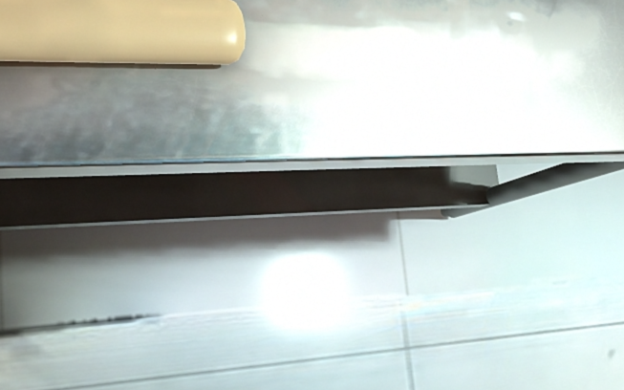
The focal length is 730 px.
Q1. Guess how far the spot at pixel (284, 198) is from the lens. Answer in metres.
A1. Looking through the camera, the spot at pixel (284, 198) is about 1.27 m away.

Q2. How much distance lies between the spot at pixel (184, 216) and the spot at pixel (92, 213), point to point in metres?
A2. The distance of the spot at pixel (184, 216) from the spot at pixel (92, 213) is about 0.15 m.

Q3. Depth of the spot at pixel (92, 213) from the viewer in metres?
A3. The spot at pixel (92, 213) appears at a camera distance of 1.15 m.

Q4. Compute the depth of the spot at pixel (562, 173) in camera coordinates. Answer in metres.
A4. The spot at pixel (562, 173) appears at a camera distance of 1.22 m.

